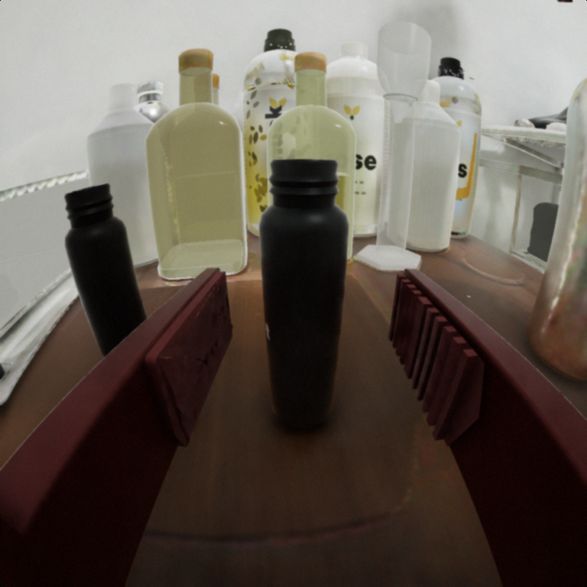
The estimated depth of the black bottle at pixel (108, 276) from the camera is 0.078 meters.
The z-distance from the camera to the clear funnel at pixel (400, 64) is 0.172 meters.
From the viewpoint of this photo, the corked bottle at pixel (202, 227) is 0.200 meters away.
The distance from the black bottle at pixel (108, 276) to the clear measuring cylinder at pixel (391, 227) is 0.215 meters.
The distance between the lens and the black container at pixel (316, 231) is 0.062 meters.
